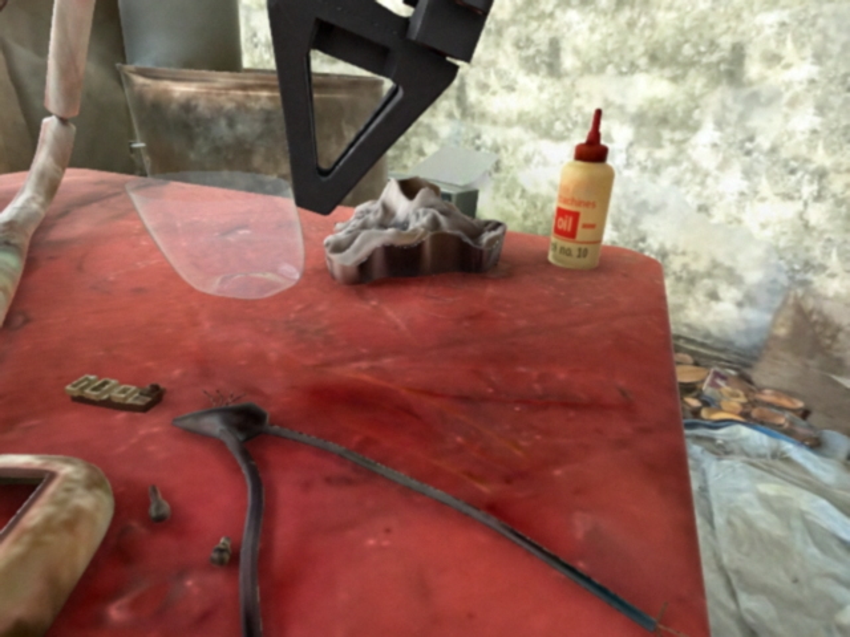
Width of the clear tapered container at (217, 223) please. To fit around the clear tapered container at (217, 223), the fingers should spread 85 mm.
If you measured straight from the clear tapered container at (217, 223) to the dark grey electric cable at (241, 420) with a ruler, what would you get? The distance of the clear tapered container at (217, 223) from the dark grey electric cable at (241, 420) is about 130 mm.
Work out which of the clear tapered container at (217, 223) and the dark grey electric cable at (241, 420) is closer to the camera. Depth-wise, of the clear tapered container at (217, 223) and the dark grey electric cable at (241, 420), the nearer is the dark grey electric cable.
